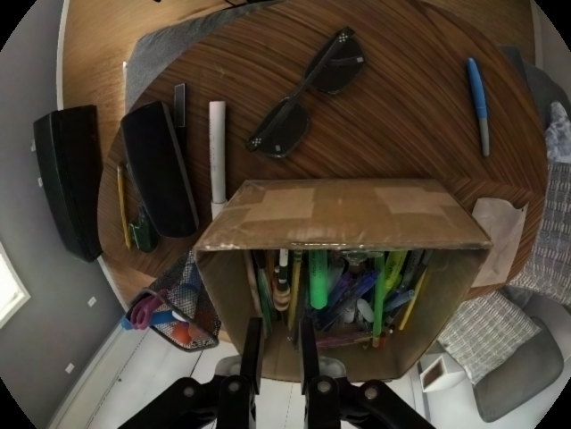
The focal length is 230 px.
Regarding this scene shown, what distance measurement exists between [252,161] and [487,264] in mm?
330

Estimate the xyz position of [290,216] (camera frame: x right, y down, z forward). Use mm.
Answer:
(3, 1, 151)

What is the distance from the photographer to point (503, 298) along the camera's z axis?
58.2 cm

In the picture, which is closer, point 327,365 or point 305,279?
point 327,365

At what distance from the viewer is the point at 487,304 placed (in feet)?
2.044

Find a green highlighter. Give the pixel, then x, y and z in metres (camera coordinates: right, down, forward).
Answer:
(315, 281), at (0.029, 0.065, 0.210)

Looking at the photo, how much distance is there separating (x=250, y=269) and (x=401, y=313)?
0.697 feet

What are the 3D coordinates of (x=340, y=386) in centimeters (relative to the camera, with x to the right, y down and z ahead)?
(2.3, 7.2, 7.4)

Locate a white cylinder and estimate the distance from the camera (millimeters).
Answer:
(219,145), 199 millimeters

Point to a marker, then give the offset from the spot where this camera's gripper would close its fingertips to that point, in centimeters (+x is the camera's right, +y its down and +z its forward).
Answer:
[482,121], offset (19.1, -15.4, 2.9)

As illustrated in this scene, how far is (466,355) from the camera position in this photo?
66.2 centimetres

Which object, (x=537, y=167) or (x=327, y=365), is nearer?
(x=327, y=365)

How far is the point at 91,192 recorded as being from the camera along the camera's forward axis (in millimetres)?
1265

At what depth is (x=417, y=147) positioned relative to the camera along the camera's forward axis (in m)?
0.182

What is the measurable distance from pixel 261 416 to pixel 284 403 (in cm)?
22.5

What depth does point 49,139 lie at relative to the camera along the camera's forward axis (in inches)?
33.10

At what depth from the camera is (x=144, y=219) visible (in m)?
0.264

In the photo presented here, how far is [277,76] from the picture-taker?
173 millimetres

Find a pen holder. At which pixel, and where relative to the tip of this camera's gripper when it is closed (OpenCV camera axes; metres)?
[209, 333], offset (-0.072, 0.052, 0.076)

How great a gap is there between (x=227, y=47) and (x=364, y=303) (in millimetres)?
276

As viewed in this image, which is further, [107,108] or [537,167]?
[107,108]
